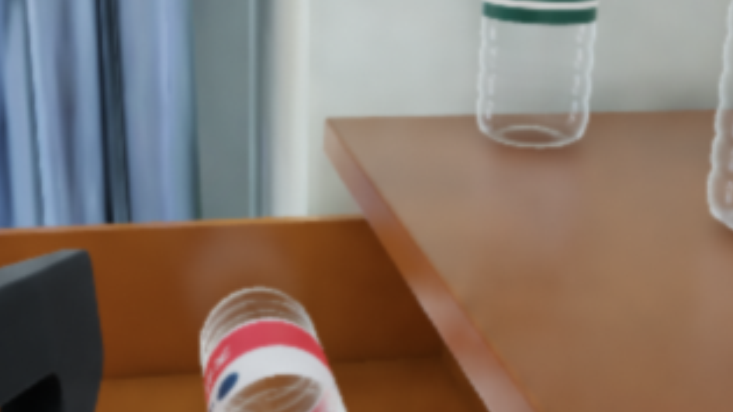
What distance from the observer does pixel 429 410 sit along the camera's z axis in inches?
25.00

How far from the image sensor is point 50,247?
0.632 metres

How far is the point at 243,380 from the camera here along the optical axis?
536 mm

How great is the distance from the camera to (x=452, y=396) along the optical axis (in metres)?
0.652

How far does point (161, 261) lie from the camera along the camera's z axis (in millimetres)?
648

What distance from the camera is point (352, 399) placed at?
2.121 ft

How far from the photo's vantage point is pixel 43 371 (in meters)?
0.105

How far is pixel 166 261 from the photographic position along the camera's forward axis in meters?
0.648
